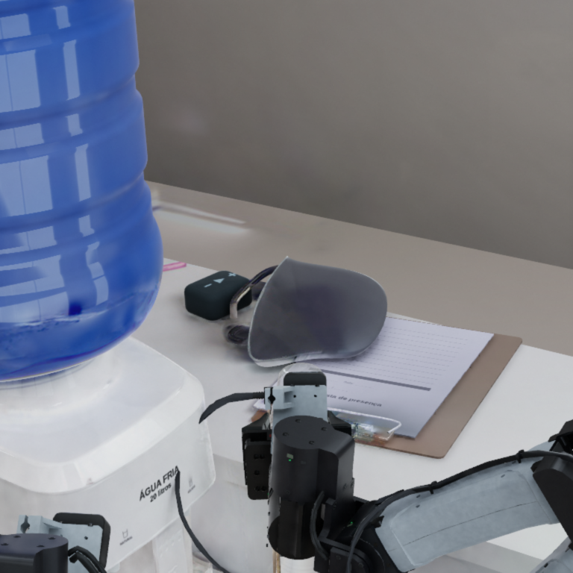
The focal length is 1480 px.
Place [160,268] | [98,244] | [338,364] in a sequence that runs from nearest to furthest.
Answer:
[98,244] → [160,268] → [338,364]

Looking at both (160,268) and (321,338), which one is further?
(321,338)

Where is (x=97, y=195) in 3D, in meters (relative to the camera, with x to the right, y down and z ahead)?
(-0.161, -0.078, 1.262)

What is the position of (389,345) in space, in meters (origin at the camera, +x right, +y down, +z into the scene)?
(0.133, 0.077, 1.919)

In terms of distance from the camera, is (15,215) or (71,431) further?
(71,431)

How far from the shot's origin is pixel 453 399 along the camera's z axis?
1789 millimetres

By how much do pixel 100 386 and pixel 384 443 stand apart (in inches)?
16.76

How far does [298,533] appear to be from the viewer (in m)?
1.36

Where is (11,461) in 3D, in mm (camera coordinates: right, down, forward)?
(-243, 155, 1311)

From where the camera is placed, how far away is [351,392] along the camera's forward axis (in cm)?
180.9

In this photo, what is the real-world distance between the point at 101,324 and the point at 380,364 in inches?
25.28

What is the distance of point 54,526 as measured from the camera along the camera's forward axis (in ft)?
3.73

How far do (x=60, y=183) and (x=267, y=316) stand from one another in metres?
0.72

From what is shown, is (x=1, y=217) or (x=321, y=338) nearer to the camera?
(x=1, y=217)

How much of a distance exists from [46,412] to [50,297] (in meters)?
0.15

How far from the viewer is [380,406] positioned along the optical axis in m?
1.77

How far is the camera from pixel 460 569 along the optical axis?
1.56 meters

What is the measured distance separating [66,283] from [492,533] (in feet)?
1.39

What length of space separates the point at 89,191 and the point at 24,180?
63 millimetres

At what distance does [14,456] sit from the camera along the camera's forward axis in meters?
1.31

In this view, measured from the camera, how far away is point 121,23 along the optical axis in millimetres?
1251

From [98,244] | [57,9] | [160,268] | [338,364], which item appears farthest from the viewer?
[338,364]

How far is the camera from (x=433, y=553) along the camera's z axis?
4.279 feet
